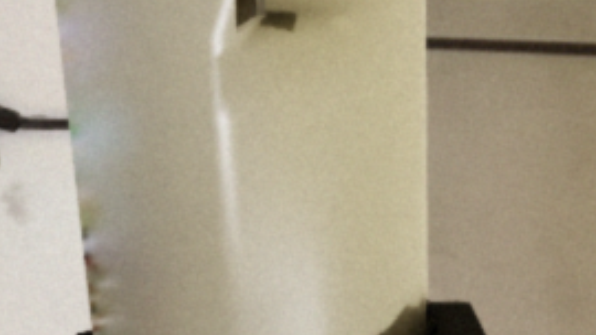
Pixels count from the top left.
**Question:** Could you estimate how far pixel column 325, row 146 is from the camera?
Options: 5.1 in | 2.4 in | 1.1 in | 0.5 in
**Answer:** 5.1 in

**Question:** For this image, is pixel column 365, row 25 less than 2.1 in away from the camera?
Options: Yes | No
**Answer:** No

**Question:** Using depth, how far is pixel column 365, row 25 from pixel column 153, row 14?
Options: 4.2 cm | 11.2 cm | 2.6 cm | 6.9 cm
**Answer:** 4.2 cm

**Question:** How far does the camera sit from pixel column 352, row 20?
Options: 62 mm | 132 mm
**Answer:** 132 mm

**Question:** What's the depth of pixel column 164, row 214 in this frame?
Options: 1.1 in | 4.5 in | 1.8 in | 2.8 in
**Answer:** 4.5 in

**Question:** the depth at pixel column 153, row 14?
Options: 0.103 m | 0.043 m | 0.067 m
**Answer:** 0.103 m

